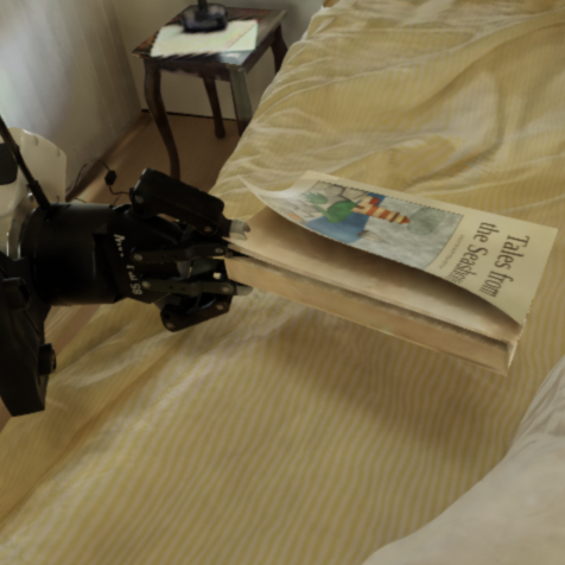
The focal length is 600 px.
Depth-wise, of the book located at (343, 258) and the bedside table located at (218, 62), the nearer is the book.
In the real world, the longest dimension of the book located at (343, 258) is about 7.8 in.
